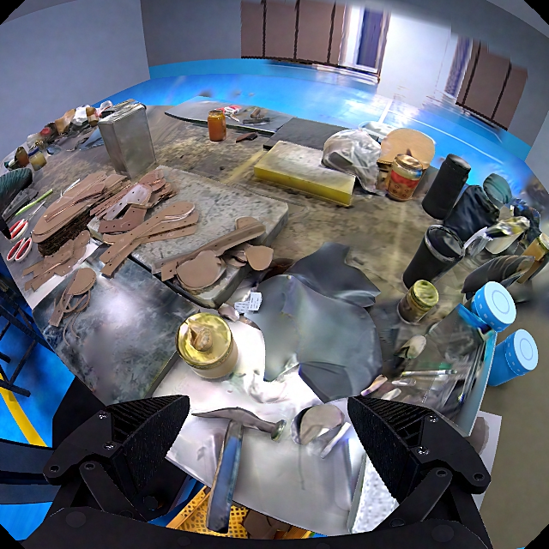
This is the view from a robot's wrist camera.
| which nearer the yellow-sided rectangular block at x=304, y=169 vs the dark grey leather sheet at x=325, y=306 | dark grey leather sheet |
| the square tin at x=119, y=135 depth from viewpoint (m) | 0.603 |
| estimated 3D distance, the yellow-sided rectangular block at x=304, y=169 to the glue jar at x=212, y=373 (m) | 0.593 |
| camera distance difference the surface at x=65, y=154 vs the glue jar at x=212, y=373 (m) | 0.586 |
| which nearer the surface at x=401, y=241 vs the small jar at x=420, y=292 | small jar at x=420, y=292 |
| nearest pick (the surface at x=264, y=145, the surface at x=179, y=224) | surface at x=179, y=224 |
